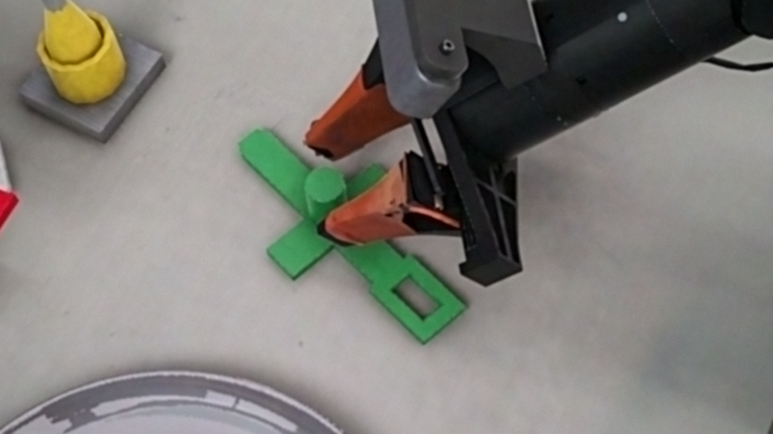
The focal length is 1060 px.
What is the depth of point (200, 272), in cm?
55.9
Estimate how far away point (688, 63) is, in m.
0.419
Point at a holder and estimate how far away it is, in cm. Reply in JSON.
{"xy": [122, 60], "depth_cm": 60.8}
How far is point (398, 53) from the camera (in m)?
0.402
